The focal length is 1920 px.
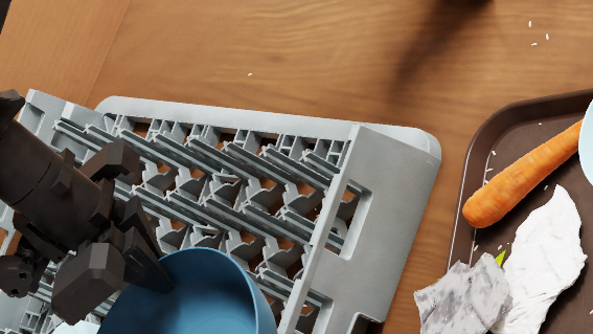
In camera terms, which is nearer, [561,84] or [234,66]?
[561,84]

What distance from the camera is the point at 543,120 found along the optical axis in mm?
1574

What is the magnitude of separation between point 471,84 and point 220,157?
25.4cm

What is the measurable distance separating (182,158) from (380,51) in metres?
0.215

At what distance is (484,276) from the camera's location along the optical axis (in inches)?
59.79

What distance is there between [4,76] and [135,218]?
0.464 metres

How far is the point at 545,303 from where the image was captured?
4.848ft

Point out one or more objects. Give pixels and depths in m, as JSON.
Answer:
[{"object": "white crumpled napkin", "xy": [556, 263], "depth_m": 1.485}, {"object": "orange carrot", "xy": [498, 196], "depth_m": 1.539}]

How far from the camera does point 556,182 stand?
60.53 inches

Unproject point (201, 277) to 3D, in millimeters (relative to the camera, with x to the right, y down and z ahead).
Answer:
(-78, 91, 1584)

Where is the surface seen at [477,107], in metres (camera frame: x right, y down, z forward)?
(0.155, -0.051, 1.639)

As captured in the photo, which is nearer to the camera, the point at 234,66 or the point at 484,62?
the point at 484,62

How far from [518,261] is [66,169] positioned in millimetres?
365

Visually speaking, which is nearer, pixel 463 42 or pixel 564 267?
pixel 564 267

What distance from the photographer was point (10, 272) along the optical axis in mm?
1536

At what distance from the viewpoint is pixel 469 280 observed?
152.2 cm

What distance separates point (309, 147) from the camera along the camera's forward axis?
5.811ft

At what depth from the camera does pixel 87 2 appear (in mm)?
2030
